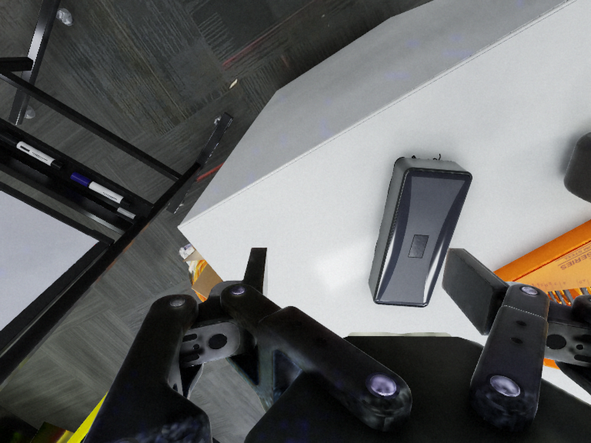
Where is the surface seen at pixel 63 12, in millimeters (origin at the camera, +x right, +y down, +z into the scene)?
(-760, -685, 1080)

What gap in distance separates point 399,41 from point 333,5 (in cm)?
79.1

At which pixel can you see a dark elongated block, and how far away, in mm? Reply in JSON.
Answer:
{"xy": [402, 260], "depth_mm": 258}

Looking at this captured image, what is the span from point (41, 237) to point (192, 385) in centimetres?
71.0

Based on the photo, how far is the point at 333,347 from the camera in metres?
0.08

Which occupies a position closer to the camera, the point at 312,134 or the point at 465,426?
the point at 465,426

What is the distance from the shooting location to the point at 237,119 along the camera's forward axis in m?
1.28

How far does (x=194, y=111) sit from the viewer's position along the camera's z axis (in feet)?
4.16

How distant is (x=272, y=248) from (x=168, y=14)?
1183mm

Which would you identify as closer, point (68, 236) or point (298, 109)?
point (298, 109)

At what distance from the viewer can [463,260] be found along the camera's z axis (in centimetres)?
14.1

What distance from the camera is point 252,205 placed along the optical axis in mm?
271

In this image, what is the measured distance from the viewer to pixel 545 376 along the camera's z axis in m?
0.35

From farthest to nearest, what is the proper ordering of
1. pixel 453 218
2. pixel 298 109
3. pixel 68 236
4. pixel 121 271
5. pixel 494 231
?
pixel 121 271 → pixel 68 236 → pixel 298 109 → pixel 494 231 → pixel 453 218

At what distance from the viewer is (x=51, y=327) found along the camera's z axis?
20.37 inches

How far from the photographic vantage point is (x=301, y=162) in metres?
0.25

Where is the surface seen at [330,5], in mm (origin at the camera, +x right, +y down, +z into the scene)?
(117, -720, 1099)
